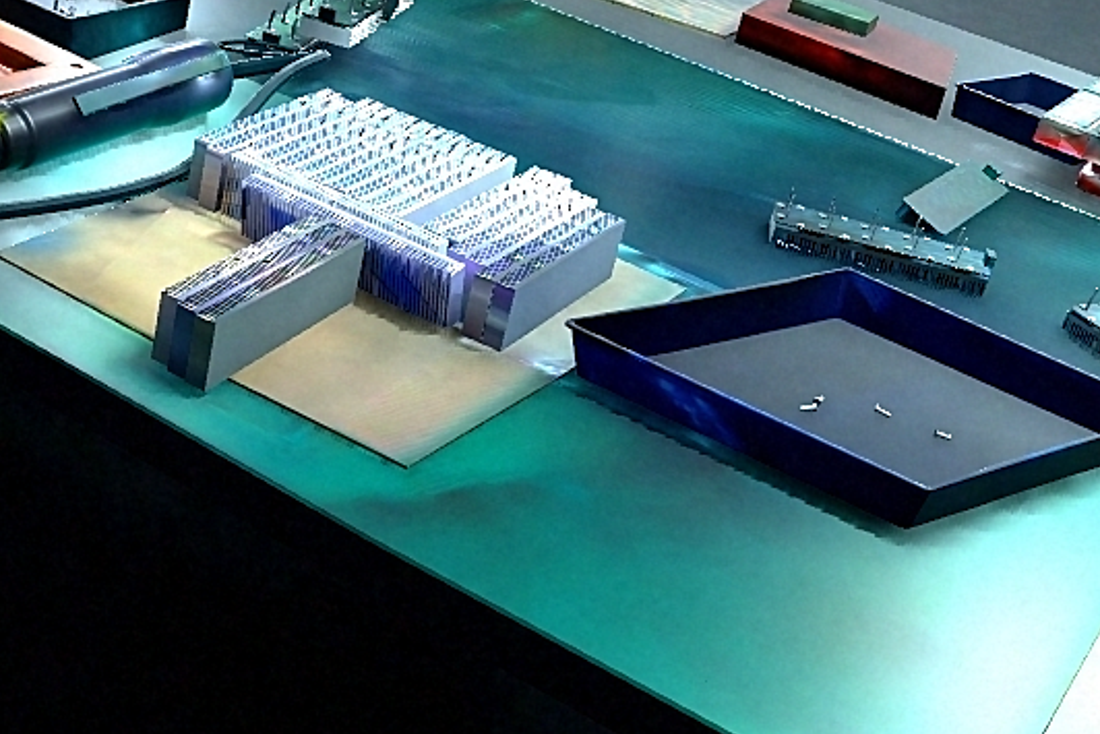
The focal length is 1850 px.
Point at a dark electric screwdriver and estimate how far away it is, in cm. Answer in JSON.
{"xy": [118, 110], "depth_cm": 129.0}
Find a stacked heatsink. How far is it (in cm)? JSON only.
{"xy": [489, 234], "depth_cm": 119.9}
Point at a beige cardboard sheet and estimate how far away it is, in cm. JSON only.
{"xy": [412, 398], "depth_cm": 107.6}
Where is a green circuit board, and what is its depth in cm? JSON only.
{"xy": [350, 9], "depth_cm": 147.2}
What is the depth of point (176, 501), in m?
2.274
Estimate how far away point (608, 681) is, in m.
0.888
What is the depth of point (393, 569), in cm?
94.1
